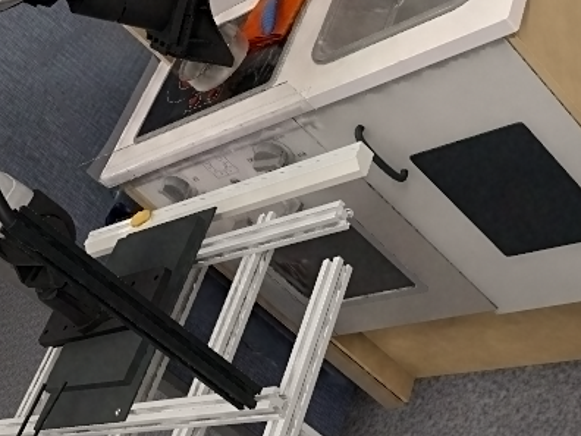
1. Quick one: depth of the silver saucepan at (207, 77) in meters?
1.23 m.
2. how far is the black rectangular panel at (486, 215) from the silver saucepan at (207, 77) in real life
I need it in meters.
0.37 m.
3. What is the depth value of pixel (550, 301) in meters?
1.32 m.
